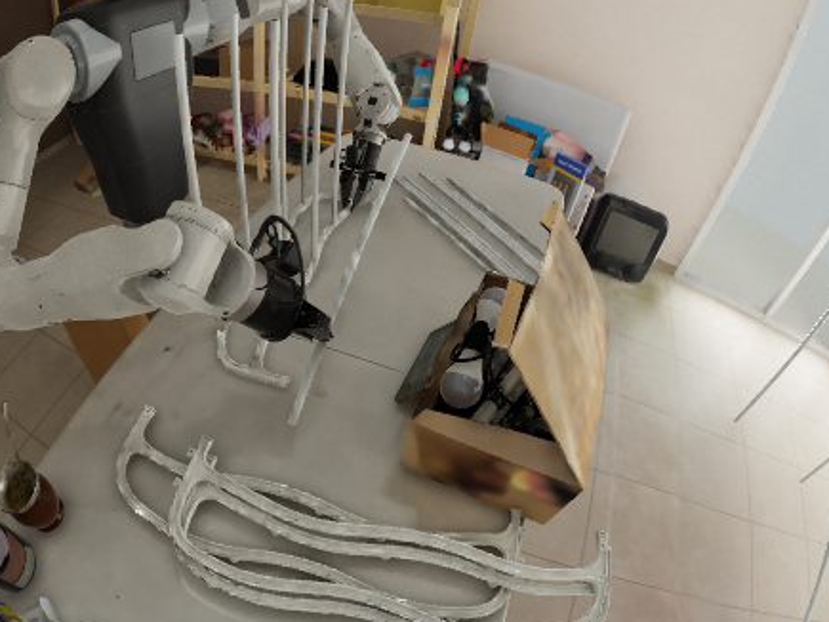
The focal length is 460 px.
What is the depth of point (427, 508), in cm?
62.1
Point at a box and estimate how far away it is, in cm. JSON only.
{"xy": [465, 458], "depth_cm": 57.3}
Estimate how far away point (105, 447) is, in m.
0.590
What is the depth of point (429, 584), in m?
0.550
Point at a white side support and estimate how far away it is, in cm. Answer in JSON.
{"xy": [488, 561], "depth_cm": 53.0}
